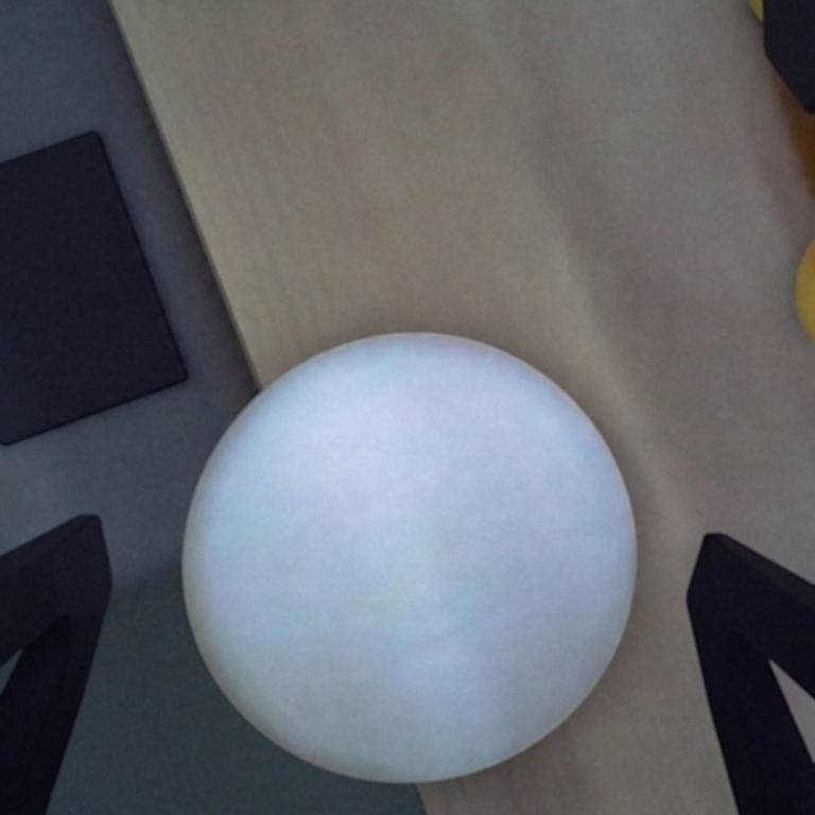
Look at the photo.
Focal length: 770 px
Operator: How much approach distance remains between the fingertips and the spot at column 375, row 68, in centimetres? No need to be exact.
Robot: About 6 centimetres
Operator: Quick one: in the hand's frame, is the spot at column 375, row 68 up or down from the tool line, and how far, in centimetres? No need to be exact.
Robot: 6 centimetres up
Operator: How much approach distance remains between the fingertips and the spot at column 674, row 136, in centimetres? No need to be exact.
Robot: About 6 centimetres
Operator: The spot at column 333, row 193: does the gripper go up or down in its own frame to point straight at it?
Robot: Up
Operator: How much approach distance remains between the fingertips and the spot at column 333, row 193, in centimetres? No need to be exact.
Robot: About 5 centimetres
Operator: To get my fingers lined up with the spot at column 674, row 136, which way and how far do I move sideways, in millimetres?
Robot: 50 millimetres to the right
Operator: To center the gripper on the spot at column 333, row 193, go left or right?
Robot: Left
